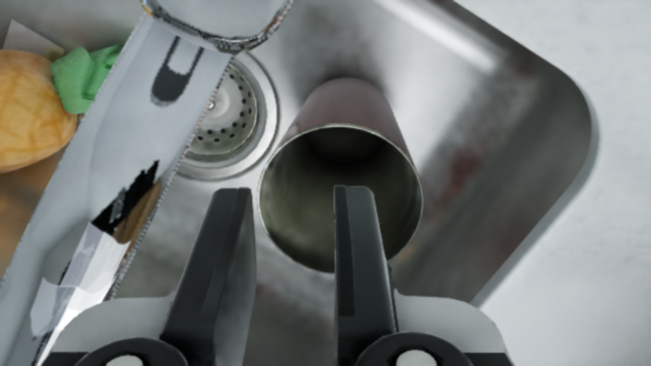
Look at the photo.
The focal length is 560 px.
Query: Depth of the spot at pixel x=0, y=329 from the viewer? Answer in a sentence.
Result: The range from the camera to the spot at pixel x=0, y=329 is 0.136 m.
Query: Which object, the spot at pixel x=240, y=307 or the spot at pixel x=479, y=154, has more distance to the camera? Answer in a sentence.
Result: Of the spot at pixel x=240, y=307 and the spot at pixel x=479, y=154, the more distant from the viewpoint is the spot at pixel x=479, y=154.
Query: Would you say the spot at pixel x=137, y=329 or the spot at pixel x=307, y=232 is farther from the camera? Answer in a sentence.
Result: As for the spot at pixel x=137, y=329 and the spot at pixel x=307, y=232, the farther away is the spot at pixel x=307, y=232.
